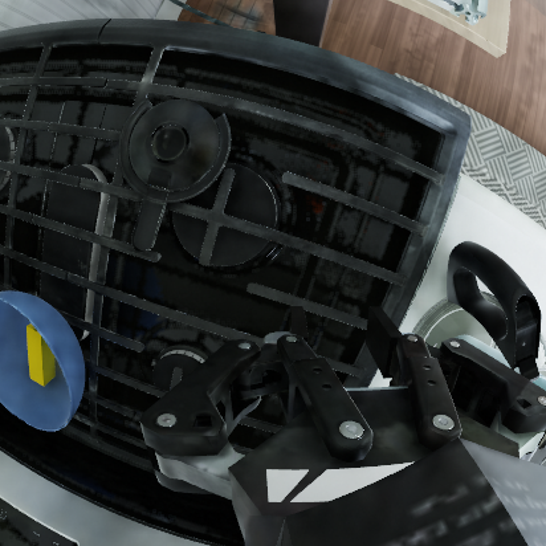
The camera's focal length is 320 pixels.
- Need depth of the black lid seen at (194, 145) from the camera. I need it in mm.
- Depth: 244 millimeters.
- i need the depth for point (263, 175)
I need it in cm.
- Looks like 30.8 centimeters.
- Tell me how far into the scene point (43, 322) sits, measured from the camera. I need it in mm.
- I'd say 237 millimeters.
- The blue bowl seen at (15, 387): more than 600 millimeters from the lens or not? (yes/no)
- No
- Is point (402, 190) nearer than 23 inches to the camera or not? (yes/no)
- Yes
